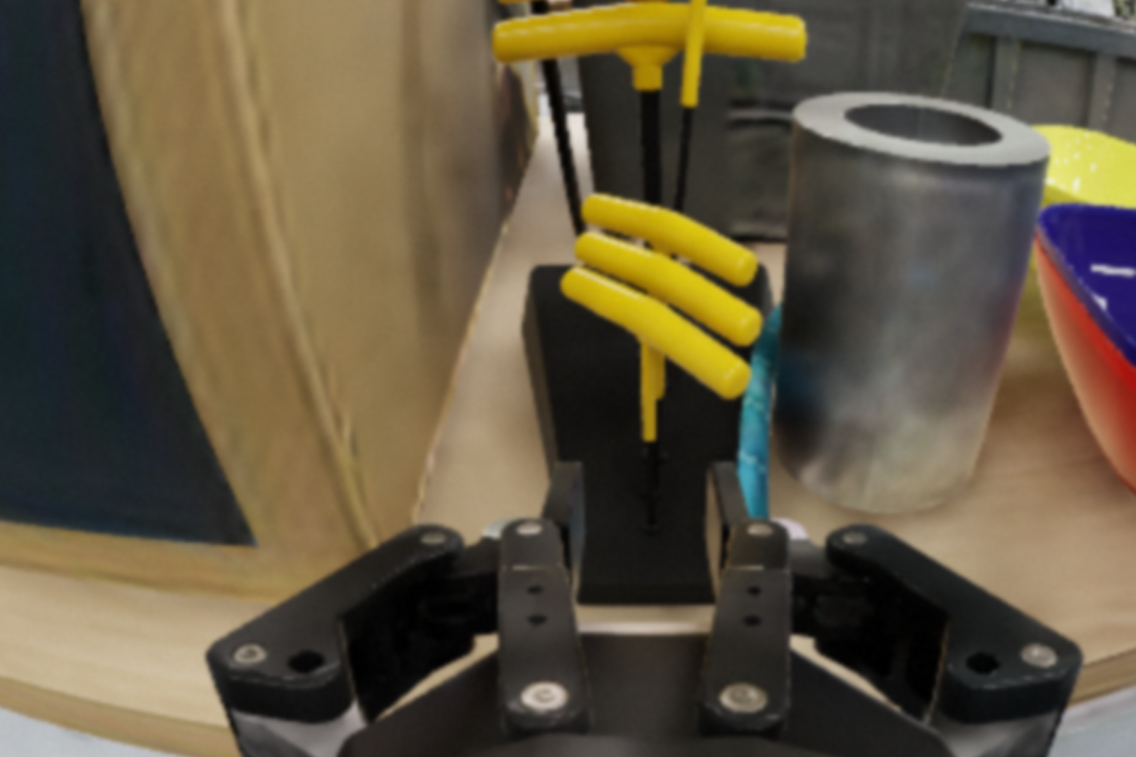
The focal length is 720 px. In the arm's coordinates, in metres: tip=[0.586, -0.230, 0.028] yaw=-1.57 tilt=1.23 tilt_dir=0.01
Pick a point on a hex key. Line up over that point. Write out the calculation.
Hex key: at (708, 353)
Going straight down, the gripper lands at: (651, 667)
Offset right in the picture ≈ 0.017 m
Offset up in the picture ≈ 0.023 m
Picture right, in the arm's axes = (cos(yaw), sin(yaw)) = (cos(-1.57), sin(-1.57)) = (0.001, -1.000)
Picture up, in the arm's axes = (-sin(yaw), cos(yaw)) = (1.000, 0.001)
Move = offset right × picture right + offset up × picture up = 0.017 × (0.001, -1.000) + 0.023 × (1.000, 0.001) = (0.023, -0.017) m
Target = tip + move = (0.586, -0.230) + (0.023, -0.017) = (0.609, -0.247) m
Length of the move = √(0.023² + (-0.017)²) = 0.029 m
Lined up before the move (within 0.02 m)? 0.029 ≥ 0.02, so no
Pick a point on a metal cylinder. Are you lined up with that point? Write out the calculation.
Metal cylinder: at (872, 216)
Going straight down, the gripper lands at: (651, 667)
Offset right in the picture ≈ 0.076 m
Offset up in the picture ≈ 0.079 m
Picture right, in the arm's axes = (cos(yaw), sin(yaw)) = (cos(-1.57), sin(-1.57)) = (0.001, -1.000)
Picture up, in the arm's axes = (-sin(yaw), cos(yaw)) = (1.000, 0.001)
Move = offset right × picture right + offset up × picture up = 0.076 × (0.001, -1.000) + 0.079 × (1.000, 0.001) = (0.079, -0.076) m
Target = tip + move = (0.586, -0.230) + (0.079, -0.076) = (0.665, -0.306) m
Length of the move = √(0.079² + (-0.076)²) = 0.110 m
Lined up (within 0.02 m)? 0.110 ≥ 0.02, so no
